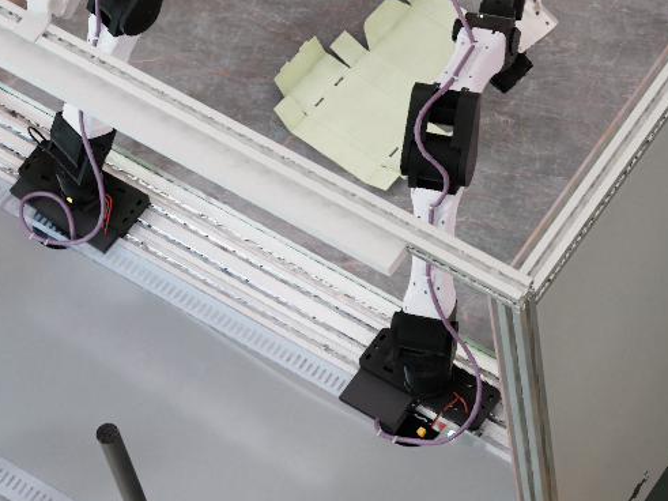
Please tell me whether the point at (113, 222) or the point at (652, 187) is farther from the camera.
The point at (113, 222)
Given 7.8 meters, is the point at (602, 236) nearer the camera than that?
Yes
Any idea how far the point at (430, 56) is from the point at (465, 49)?
About 0.42 meters
Checking: how far is the point at (430, 56) from my camera right now?
About 4.45 meters
Depth of the point at (353, 79) from the viewer?
About 4.45 meters
What's the depth of the point at (465, 49) in this frame?
About 4.03 meters
